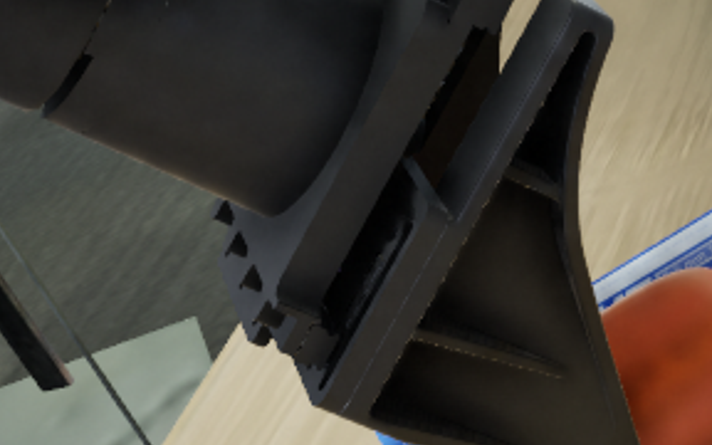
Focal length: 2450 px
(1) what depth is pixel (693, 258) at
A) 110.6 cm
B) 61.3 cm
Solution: B
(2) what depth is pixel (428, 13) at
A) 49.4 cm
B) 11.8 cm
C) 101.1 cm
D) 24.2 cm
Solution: A
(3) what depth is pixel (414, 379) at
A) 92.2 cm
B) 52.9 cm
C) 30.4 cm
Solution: B
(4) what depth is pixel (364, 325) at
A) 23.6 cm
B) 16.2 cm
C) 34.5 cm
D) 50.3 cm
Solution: D
